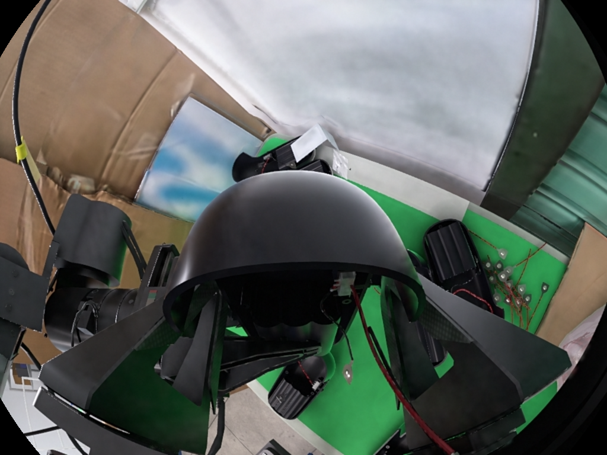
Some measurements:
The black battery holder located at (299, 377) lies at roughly 28.5 cm from the camera.
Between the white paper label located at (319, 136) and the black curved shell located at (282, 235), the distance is 31.7 cm.
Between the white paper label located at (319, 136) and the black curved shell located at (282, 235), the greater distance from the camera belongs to the white paper label.
